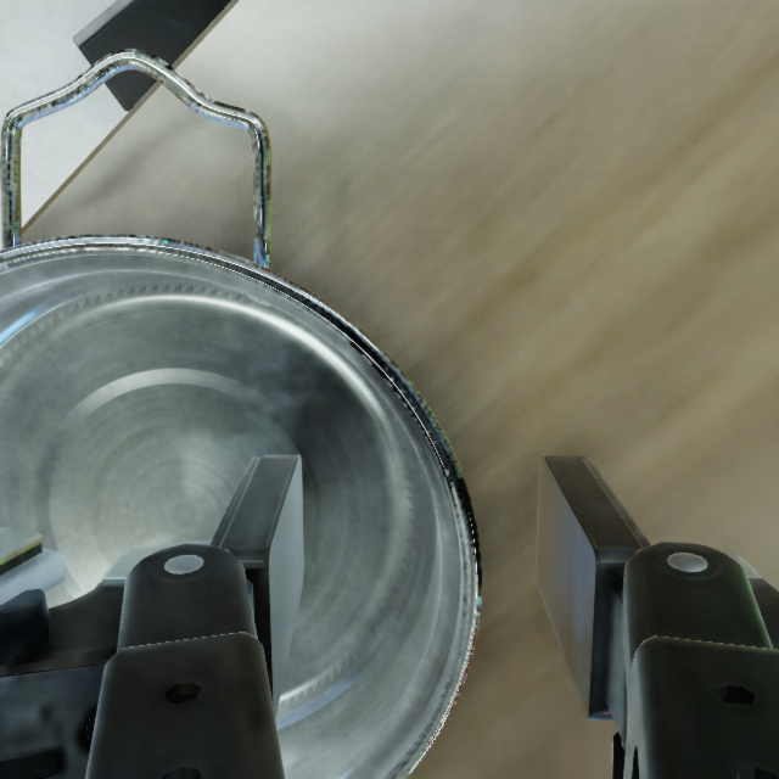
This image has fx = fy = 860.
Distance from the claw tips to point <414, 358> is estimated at 2.7 cm.
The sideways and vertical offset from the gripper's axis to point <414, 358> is 0.1 cm to the left and 2.1 cm up.
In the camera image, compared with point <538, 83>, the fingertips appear lower.
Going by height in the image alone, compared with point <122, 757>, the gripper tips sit higher.
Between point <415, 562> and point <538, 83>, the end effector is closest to point <415, 562>.
